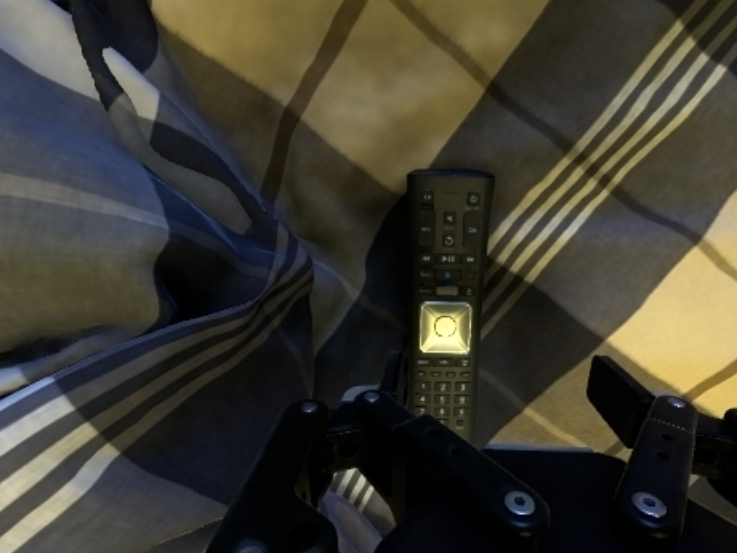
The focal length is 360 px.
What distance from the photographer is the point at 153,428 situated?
123mm

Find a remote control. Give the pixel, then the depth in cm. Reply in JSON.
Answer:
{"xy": [438, 358], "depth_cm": 21.9}

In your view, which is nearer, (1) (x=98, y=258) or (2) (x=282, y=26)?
(1) (x=98, y=258)

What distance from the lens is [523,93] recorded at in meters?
0.201

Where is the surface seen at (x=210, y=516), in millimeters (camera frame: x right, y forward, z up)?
(-51, 126, -84)

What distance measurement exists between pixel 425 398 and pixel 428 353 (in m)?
0.031

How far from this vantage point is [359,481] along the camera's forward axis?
243 millimetres

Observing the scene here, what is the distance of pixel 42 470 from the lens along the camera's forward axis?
103 millimetres

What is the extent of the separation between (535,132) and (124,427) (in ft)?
0.730

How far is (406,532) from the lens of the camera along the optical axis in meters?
0.065

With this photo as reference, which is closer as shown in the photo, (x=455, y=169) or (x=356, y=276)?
(x=455, y=169)

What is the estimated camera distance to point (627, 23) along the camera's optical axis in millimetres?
179

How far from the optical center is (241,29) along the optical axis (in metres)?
0.204

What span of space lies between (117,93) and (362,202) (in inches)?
4.59

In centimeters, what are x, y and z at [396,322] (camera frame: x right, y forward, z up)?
(2.5, 25.0, -3.5)

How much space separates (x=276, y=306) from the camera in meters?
0.172

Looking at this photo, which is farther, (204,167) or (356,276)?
(356,276)

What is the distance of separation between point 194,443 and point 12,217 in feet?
0.277
